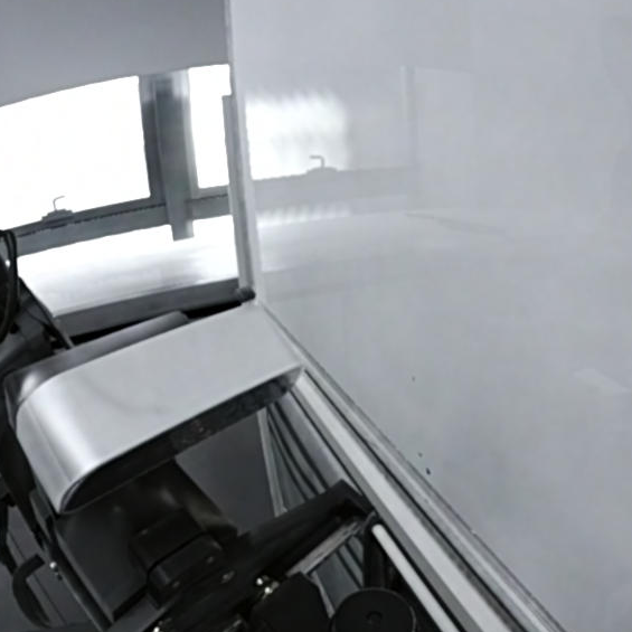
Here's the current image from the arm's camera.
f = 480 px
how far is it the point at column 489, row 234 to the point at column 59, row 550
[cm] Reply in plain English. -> The distance is about 19.6 cm.
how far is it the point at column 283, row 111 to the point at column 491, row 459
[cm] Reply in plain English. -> The distance is about 35.6 cm.
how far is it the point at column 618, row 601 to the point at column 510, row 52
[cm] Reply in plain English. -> The distance is about 20.6 cm.
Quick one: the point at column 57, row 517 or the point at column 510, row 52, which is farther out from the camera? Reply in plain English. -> The point at column 510, row 52, I'd say.
